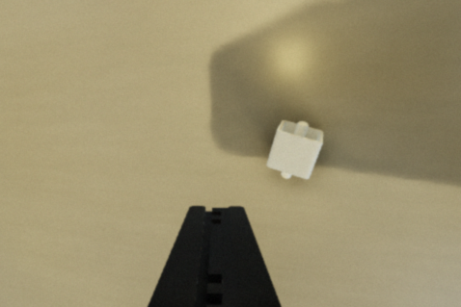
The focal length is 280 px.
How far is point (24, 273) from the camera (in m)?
0.257
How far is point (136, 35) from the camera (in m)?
0.133
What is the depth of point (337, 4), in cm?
10.3
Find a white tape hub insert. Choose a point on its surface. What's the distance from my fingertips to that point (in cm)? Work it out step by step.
Where the fingertips would meet: at (216, 238), depth: about 6.6 cm
White tape hub insert: at (291, 156), depth: about 11.1 cm
Ahead = object depth - fingertip depth = 11.1 - 6.6 = 4.5 cm
Right of the fingertips: about 2.9 cm
Down from the fingertips: about -2.1 cm
Distance = sqrt(ahead^2 + right^2 + down^2) = sqrt(4.5^2 + 2.9^2 + (-2.1)^2) = 5.8 cm
